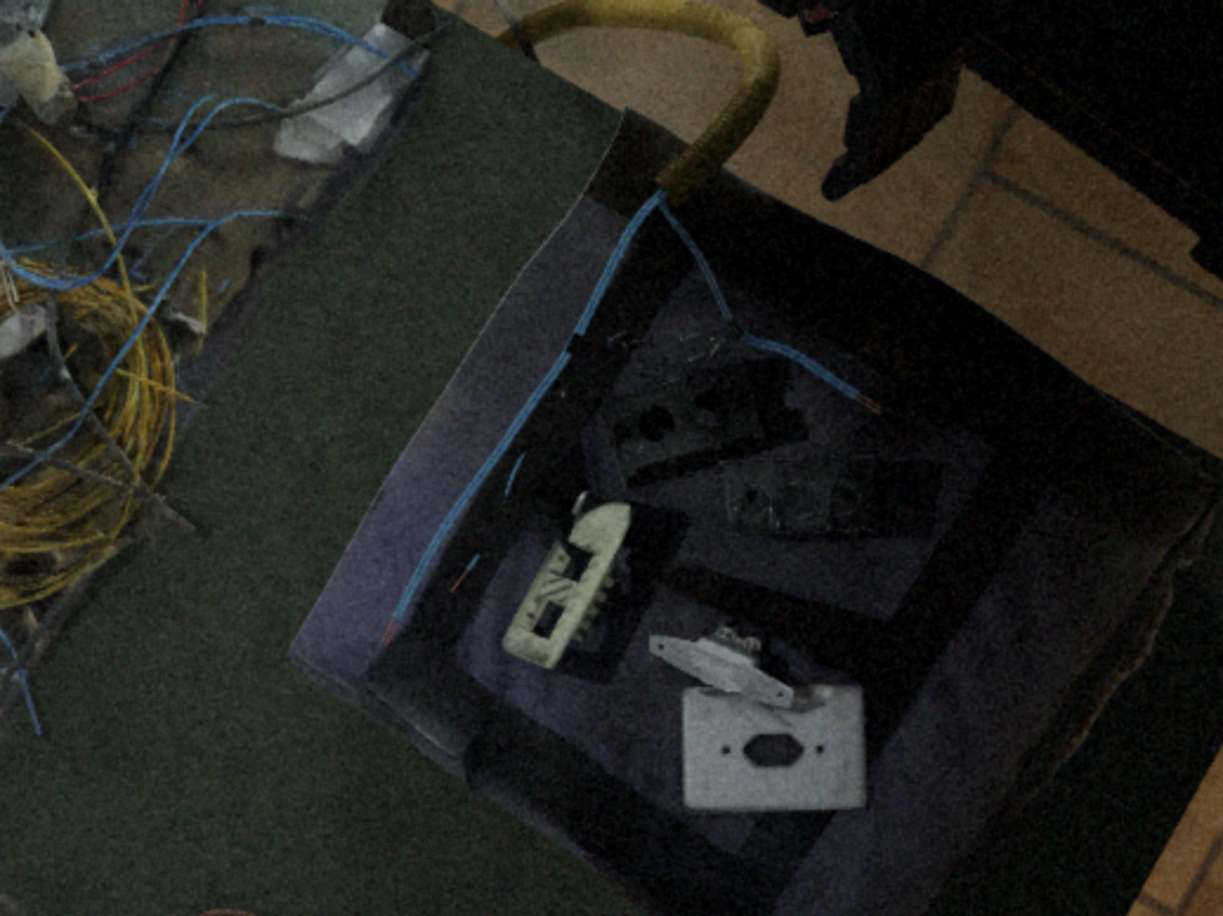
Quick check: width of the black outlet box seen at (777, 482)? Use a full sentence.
Edge to edge, the black outlet box seen at (777, 482) spans 5 cm.
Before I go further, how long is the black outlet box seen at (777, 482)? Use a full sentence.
The estimated length of the black outlet box seen at (777, 482) is 9 cm.
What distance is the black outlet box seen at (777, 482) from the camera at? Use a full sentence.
The depth at the black outlet box seen at (777, 482) is 299 cm.
